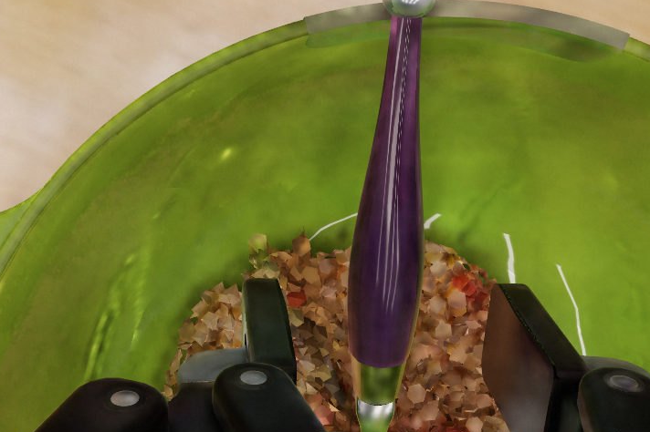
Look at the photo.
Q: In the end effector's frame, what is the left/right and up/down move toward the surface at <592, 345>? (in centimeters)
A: It's 6.6 cm right and 2.9 cm down.
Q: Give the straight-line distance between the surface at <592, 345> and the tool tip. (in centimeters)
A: I'd put it at 8.4 cm.
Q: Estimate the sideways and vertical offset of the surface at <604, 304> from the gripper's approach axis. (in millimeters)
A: You'd move 68 mm right and 17 mm down.
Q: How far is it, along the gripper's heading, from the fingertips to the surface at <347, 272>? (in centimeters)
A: Looks like 5.1 cm.
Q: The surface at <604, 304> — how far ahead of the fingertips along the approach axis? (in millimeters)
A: Still 43 mm.
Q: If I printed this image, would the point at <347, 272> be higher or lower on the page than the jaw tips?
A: In the image, the point at <347, 272> appears higher than the jaw tips.
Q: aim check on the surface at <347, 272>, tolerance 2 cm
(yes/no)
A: yes
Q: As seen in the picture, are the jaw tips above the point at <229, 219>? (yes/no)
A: No.
